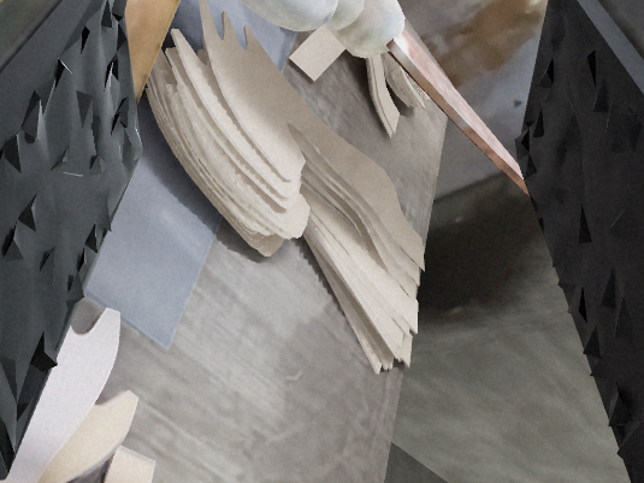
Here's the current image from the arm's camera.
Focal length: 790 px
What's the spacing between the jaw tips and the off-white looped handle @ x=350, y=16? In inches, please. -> 6.3 in
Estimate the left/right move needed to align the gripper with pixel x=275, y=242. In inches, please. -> Left 1.4 in
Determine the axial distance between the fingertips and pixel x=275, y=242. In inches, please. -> 12.7 in
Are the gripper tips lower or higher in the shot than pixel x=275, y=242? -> Higher
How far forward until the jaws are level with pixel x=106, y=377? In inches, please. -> 7.2 in
